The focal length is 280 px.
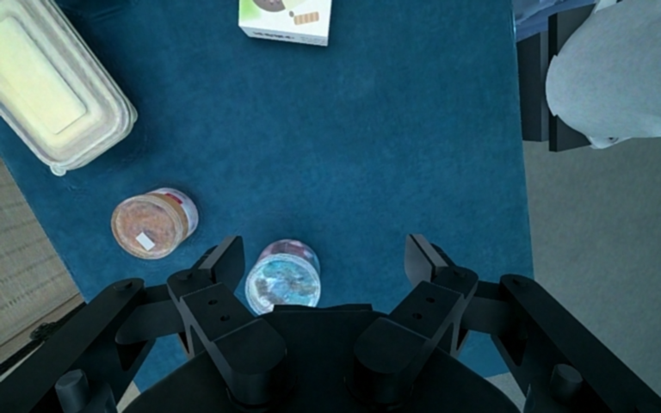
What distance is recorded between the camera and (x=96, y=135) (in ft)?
1.079

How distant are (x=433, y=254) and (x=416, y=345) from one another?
0.219 feet

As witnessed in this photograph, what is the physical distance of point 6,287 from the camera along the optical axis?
763mm

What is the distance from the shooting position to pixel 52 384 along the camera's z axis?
6.1cm

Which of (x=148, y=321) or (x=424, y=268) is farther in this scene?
(x=424, y=268)

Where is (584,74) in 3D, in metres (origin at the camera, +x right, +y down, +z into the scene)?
(0.290, -0.151, 0.324)

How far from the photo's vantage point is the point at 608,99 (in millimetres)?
310

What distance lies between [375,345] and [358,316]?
0.88 inches

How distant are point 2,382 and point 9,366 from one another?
0.725 metres

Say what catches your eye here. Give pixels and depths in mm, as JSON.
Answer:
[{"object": "lidded food container", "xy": [130, 116], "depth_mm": 327}, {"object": "orange-brown jar", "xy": [192, 219], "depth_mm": 400}]

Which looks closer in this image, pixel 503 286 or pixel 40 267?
pixel 503 286

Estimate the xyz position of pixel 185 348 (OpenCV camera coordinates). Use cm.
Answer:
(-4.9, 4.8, 9.6)

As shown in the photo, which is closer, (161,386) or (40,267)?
(161,386)

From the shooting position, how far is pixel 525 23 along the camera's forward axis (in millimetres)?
587

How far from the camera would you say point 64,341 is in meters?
0.073

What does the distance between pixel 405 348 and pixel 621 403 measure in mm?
43

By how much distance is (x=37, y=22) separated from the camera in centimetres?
29.5

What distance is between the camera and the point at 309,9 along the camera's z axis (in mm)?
312
